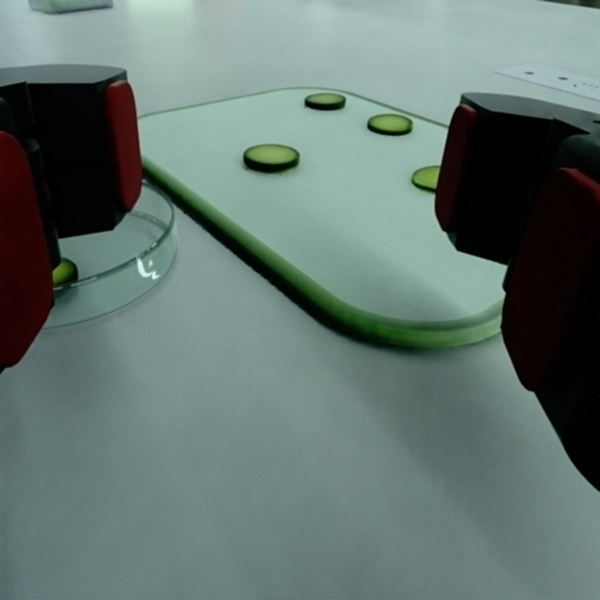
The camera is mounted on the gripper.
Give the depth of the green cucumber slice at [270, 157] relative to the camera. (in cm) 27.9
whether the white power strip at [537, 73] is farther from the viewer than the point at [451, 313] yes
Between the point at [123, 528] and the point at [243, 352], how much farther out is the latter (cm)? 5.0
Tell me the distance from the viewpoint to the point at [214, 416]. (in cm) 14.9
